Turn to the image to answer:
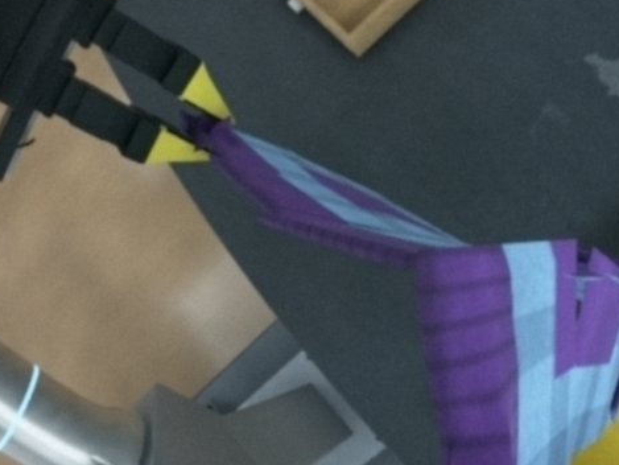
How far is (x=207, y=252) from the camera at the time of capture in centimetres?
155.1

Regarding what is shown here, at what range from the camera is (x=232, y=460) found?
750mm

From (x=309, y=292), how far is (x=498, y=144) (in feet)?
0.847

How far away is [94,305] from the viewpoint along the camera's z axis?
170.1 centimetres

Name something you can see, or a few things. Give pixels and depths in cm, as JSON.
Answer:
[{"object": "checkered cloth", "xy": [500, 317], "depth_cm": 11.0}]

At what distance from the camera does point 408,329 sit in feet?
1.840

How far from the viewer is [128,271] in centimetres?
165.7

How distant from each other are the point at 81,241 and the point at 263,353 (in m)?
0.836

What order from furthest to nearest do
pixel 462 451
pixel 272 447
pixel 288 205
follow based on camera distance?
pixel 272 447
pixel 288 205
pixel 462 451

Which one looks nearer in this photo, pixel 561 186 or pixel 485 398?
pixel 485 398

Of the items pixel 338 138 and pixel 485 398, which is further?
pixel 338 138

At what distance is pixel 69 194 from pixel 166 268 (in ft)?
1.657

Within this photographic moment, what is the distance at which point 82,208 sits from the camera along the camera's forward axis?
5.782 feet

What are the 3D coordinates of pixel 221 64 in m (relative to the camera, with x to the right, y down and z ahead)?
(-0.120, -0.211, 0.686)

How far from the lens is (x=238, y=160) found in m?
0.246

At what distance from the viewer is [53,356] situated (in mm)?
1760

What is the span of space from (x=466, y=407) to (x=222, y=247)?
1.469 m

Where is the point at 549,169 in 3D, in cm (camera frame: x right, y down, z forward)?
(24.3, -6.2, 52.0)
